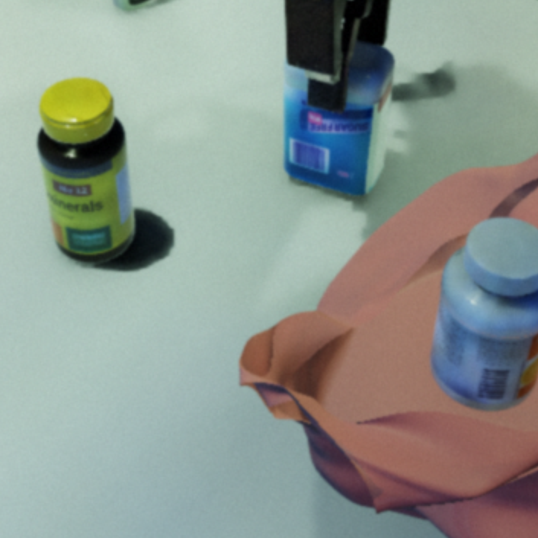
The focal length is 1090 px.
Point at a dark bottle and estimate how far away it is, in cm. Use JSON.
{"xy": [80, 195], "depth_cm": 60.7}
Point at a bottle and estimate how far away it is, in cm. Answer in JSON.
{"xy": [493, 355], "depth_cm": 52.2}
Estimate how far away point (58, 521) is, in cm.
52.4
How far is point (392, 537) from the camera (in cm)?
51.0
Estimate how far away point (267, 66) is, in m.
0.78
